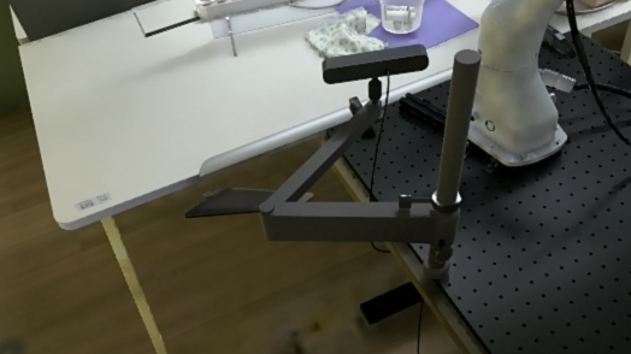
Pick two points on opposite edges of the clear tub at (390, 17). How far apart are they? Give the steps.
Real size ≈ 10.2 cm
Edges: (381, 10), (422, 10)
Size in pixels = 422 − 381 = 41 px
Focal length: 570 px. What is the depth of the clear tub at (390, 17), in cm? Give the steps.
Distance from the camera = focal length × real size / size in pixels = 570 × 10.2 / 41 = 141.8 cm
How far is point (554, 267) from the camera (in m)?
0.963
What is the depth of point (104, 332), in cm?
188.9
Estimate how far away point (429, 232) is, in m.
0.885
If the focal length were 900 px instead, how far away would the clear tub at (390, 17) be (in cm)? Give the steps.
Distance from the camera = focal length × real size / size in pixels = 900 × 10.2 / 41 = 223.9 cm
